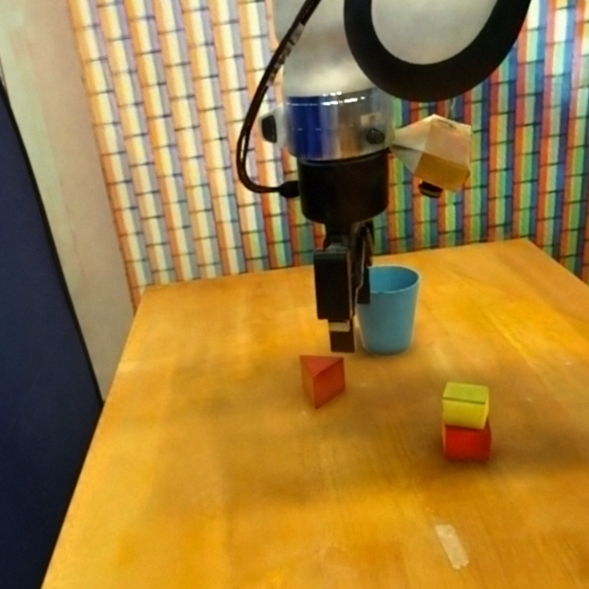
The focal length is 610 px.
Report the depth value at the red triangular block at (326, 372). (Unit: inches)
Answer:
24.1 inches
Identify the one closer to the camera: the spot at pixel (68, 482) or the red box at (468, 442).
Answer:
The red box at (468, 442)
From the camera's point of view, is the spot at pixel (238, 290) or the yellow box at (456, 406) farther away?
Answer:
The spot at pixel (238, 290)
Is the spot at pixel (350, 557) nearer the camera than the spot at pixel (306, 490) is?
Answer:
Yep
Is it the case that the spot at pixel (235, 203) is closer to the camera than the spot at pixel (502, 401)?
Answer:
Nope
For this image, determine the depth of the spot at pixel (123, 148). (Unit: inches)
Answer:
37.6 inches
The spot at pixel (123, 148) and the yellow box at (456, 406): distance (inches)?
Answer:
26.7 inches
